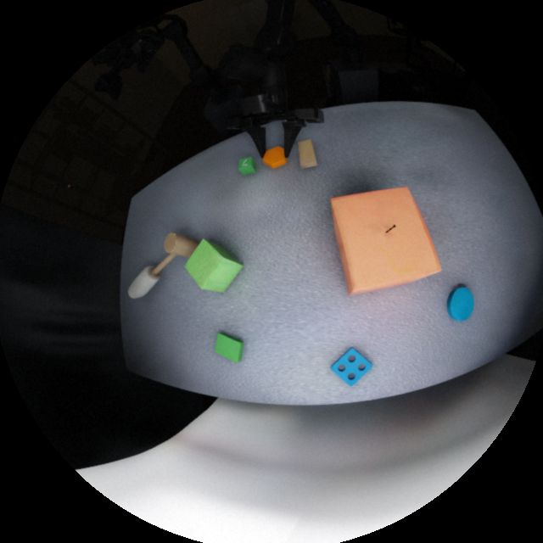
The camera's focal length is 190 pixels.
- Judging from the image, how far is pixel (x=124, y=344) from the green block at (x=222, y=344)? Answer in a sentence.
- Pixel (x=124, y=344) and the green block at (x=222, y=344) sit about 40.0 cm from each other.
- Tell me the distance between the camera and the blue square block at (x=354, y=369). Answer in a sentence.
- Measured from the camera, the blue square block at (x=354, y=369) is 23.0 cm away.
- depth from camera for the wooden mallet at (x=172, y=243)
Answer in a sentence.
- Along the camera's viewing axis, the wooden mallet at (x=172, y=243) is 31.0 cm out.
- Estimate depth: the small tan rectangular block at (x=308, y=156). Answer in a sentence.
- The small tan rectangular block at (x=308, y=156) lies at roughly 31.1 cm from the camera.
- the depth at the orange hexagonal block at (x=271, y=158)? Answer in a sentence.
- The orange hexagonal block at (x=271, y=158) is at a depth of 33.4 cm.
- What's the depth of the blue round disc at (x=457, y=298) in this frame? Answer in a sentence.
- The blue round disc at (x=457, y=298) appears at a camera distance of 18.6 cm.
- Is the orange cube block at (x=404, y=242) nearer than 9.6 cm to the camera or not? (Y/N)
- N
